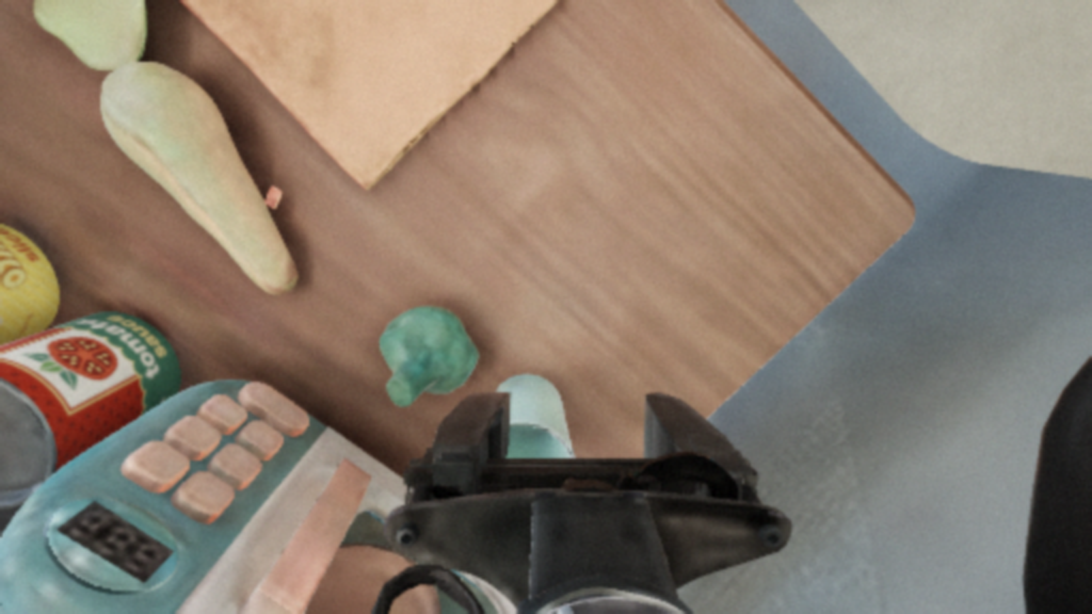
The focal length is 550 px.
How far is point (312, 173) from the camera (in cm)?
27.9
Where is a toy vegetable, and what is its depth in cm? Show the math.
Pixel: (169, 128)
Edges: (136, 164), (217, 106)
Size in the image = √((217 − 136)² + (164 − 106)²) = 100 px
Physical size ≈ 4.3 cm
Depth = focal length × physical size / size in the image = 550 × 4.3 / 100 = 23.6 cm
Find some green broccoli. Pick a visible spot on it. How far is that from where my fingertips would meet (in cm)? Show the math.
Where the fingertips would meet: at (575, 420), depth ≈ 20.3 cm
Green broccoli: at (425, 354), depth ≈ 26.6 cm
Forward = object depth − fingertip depth = 26.6 − 20.3 = 6.3 cm
Right of the fingertips ≈ -7.0 cm
Down from the fingertips ≈ -1.9 cm
Distance = √(forward² + right² + down²) = √(6.3² + (-7.0)² + (-1.9)²) = 9.6 cm
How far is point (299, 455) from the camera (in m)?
0.275
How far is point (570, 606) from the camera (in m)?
0.090
